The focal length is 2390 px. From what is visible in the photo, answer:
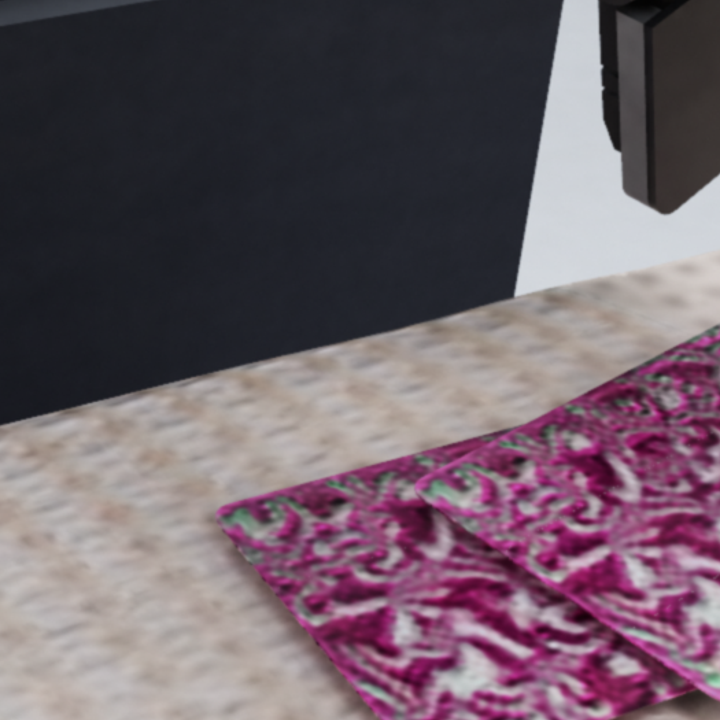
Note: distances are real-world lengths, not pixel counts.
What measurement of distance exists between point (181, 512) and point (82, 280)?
168 millimetres

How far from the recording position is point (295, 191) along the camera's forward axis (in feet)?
1.656

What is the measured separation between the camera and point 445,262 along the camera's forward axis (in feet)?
1.777

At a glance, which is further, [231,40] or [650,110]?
[231,40]

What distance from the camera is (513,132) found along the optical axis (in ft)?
1.745

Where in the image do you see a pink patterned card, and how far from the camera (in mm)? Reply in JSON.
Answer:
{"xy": [676, 504], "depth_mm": 327}

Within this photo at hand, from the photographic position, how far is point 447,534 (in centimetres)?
32.1

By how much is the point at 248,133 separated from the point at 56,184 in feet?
0.142

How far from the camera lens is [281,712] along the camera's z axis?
29.3 cm

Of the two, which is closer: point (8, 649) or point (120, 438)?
point (8, 649)

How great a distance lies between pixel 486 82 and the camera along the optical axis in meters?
0.519

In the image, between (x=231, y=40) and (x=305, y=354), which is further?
(x=231, y=40)

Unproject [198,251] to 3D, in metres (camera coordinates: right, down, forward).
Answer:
(-0.033, -0.022, 0.498)

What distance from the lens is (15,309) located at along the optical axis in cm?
48.0

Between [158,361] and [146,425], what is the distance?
16.9cm

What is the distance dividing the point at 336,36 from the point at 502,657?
0.707 ft

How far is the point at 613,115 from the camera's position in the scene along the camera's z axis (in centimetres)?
35.9

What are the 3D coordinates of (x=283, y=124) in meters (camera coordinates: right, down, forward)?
(-0.016, -0.048, 0.493)
